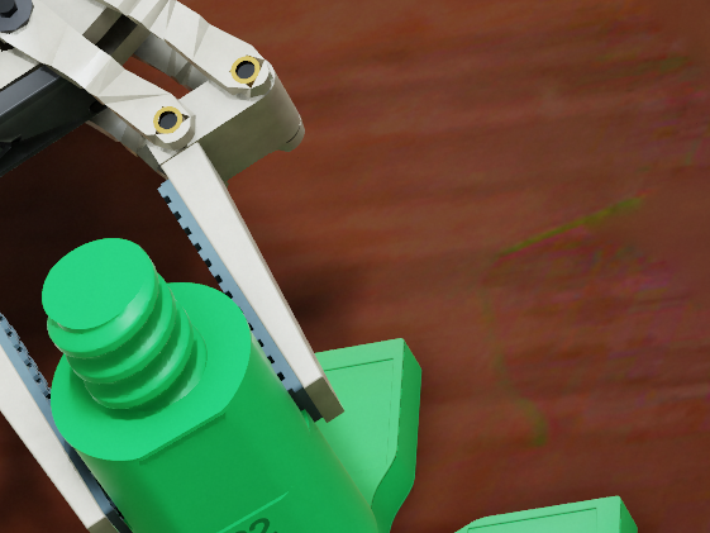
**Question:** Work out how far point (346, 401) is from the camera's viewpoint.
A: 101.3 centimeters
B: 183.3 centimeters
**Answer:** A

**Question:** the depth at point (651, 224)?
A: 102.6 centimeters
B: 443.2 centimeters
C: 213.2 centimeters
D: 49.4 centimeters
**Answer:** A

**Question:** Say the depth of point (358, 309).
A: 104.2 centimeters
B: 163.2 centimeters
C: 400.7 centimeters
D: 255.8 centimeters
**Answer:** A

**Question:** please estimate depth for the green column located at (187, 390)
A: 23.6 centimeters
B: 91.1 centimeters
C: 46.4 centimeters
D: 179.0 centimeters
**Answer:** B

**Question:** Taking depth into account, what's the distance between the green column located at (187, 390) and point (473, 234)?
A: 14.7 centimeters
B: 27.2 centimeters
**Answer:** A

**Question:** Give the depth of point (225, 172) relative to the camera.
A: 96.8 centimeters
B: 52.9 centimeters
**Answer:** A

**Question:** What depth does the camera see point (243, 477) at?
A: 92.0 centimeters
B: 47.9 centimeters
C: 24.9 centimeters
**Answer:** A

